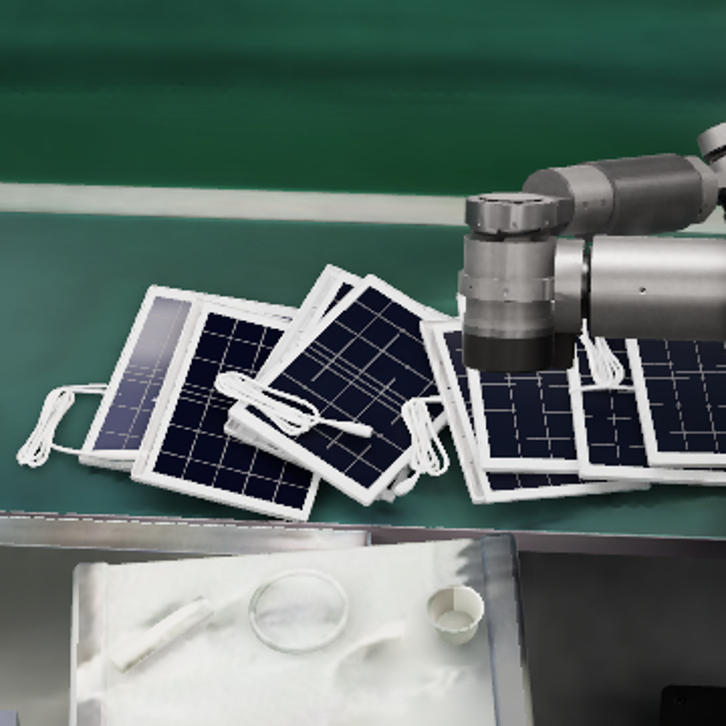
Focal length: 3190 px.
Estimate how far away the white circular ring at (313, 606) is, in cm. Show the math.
Real span ≈ 8.4 cm
Edge pixels: (248, 611), (350, 611)
Span in the image = 350 - 248 = 102 px
Depth = focal length × real span / span in the image = 3190 × 8.4 / 102 = 262.7 cm
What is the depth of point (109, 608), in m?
2.65
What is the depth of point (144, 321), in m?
3.07
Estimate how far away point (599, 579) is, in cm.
375.1
